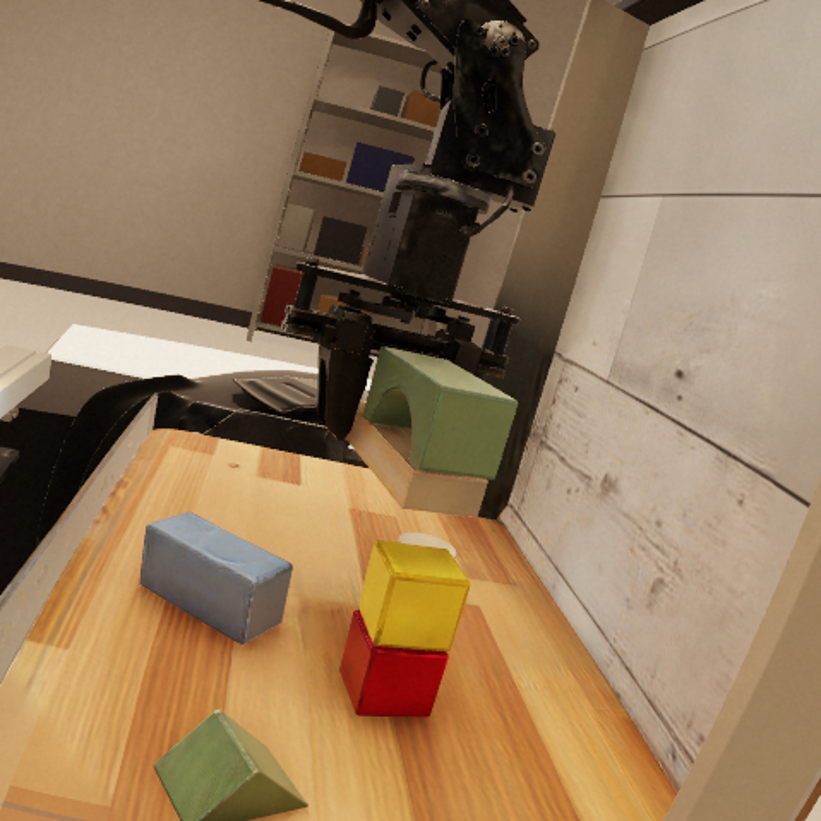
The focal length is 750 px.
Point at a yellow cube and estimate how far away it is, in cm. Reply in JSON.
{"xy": [395, 592], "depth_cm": 25.0}
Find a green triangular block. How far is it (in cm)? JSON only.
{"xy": [245, 780], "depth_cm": 18.8}
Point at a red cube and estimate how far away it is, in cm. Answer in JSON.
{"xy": [377, 681], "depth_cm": 25.8}
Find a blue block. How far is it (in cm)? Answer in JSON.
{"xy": [216, 568], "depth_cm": 27.9}
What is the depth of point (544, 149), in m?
0.28
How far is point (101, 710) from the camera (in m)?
0.22
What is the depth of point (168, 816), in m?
0.18
